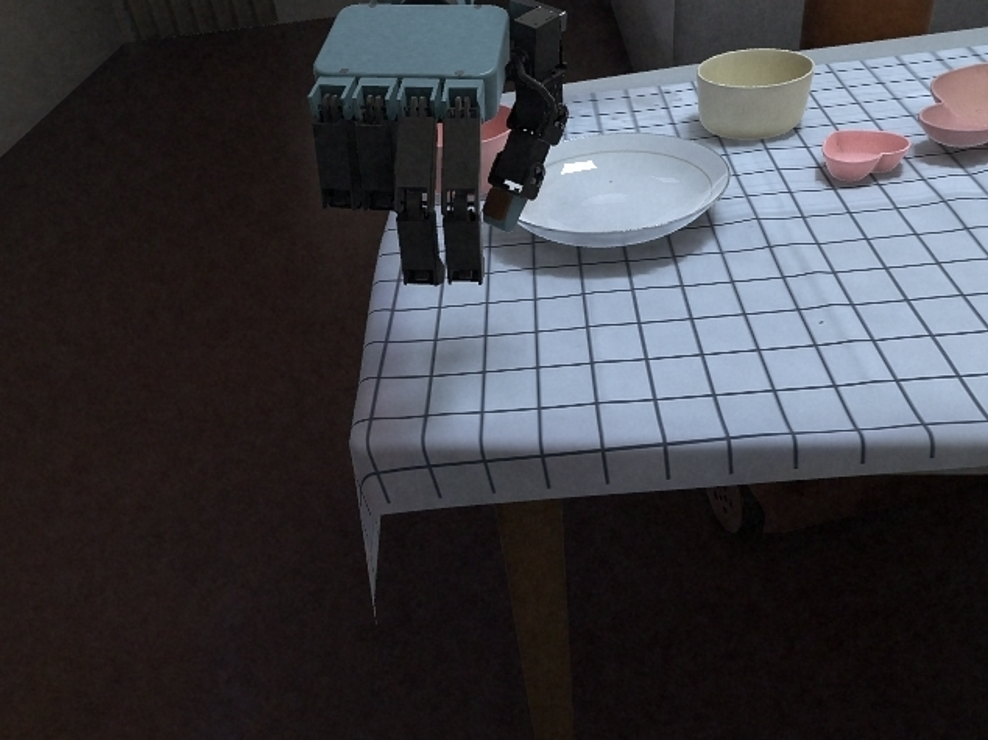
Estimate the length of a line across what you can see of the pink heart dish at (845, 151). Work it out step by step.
Physical size ≈ 6.8 cm
Edges: (822, 155), (905, 155)
Size in the image = 905 - 822 = 83 px
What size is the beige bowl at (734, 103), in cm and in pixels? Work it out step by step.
Physical size ≈ 10.2 cm
Edges: (698, 94), (808, 94)
Size in the image = 808 - 698 = 110 px
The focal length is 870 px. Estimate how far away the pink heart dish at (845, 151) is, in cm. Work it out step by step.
Depth = focal length · physical size / size in the image = 870 · 6.8 / 83 = 71.3 cm
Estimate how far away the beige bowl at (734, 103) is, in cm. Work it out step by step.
Depth = focal length · physical size / size in the image = 870 · 10.2 / 110 = 80.7 cm
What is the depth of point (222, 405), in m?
1.860
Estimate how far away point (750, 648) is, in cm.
125.1
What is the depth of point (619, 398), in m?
0.569
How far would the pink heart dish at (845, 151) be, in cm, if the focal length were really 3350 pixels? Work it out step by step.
Depth = focal length · physical size / size in the image = 3350 · 6.8 / 83 = 274.5 cm
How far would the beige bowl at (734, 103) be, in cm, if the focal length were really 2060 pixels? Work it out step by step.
Depth = focal length · physical size / size in the image = 2060 · 10.2 / 110 = 191.0 cm
